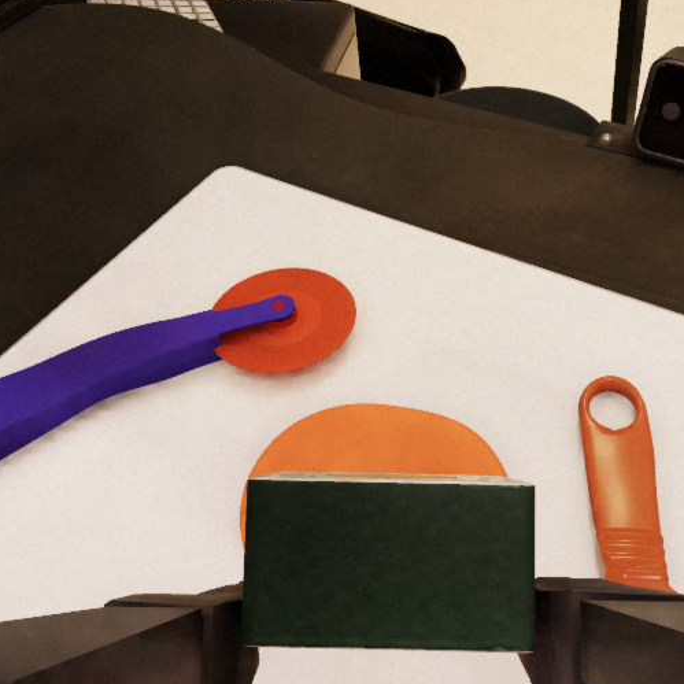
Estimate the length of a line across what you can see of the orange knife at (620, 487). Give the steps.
Real size: about 2.3 cm
Edges: (588, 493), (656, 482)
Apparent size = sqrt((656 - 588)^2 + (493 - 482)^2) = 69 px
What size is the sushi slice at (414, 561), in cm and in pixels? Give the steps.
Real size: about 3.6 cm
Edges: (244, 558), (534, 564)
Apparent size = sqrt((534 - 244)^2 + (564 - 558)^2) = 290 px
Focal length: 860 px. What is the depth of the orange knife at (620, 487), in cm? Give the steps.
Depth = focal length * real size / apparent size = 860 * 2.3 / 69 = 28.7 cm
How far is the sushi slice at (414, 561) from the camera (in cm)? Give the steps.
Depth = focal length * real size / apparent size = 860 * 3.6 / 290 = 10.7 cm
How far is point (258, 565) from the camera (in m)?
0.106
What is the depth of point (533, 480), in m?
0.294
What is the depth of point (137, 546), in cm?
28.7
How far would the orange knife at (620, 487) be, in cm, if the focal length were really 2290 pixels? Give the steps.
Depth = focal length * real size / apparent size = 2290 * 2.3 / 69 = 76.3 cm
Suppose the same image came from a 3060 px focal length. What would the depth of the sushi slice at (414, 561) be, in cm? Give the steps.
Depth = focal length * real size / apparent size = 3060 * 3.6 / 290 = 38.0 cm
